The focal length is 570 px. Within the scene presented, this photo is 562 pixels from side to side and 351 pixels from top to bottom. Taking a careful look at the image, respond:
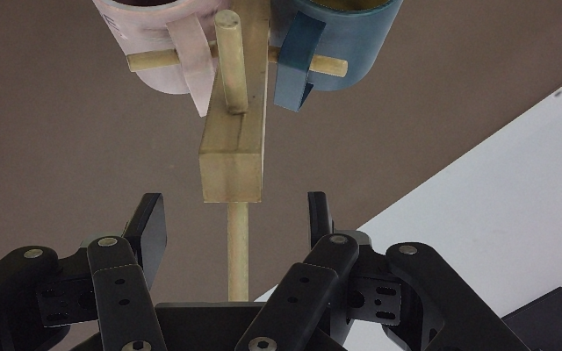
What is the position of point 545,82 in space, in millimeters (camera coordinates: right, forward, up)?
(268, 576, 94)

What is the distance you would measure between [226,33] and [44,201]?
0.536 m

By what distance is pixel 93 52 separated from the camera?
55.6cm

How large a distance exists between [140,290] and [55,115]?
0.515 metres

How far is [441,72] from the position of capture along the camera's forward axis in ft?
1.867

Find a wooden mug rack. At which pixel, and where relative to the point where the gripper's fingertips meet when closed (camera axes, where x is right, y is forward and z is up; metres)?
[240,73], offset (0.000, 0.010, 0.055)

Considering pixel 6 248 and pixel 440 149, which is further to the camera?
pixel 6 248

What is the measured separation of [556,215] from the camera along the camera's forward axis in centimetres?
68.2

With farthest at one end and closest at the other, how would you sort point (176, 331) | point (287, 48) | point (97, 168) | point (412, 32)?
point (97, 168) → point (412, 32) → point (287, 48) → point (176, 331)

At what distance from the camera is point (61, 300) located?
6.26 inches

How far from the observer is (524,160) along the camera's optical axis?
0.634 metres

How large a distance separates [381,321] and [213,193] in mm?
96

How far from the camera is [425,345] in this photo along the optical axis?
0.477 feet

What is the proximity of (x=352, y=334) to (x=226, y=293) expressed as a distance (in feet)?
0.642

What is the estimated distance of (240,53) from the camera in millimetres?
216

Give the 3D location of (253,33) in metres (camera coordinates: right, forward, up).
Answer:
(-0.015, 0.317, 0.079)

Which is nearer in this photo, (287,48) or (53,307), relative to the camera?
(53,307)

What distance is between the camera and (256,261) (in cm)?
72.6
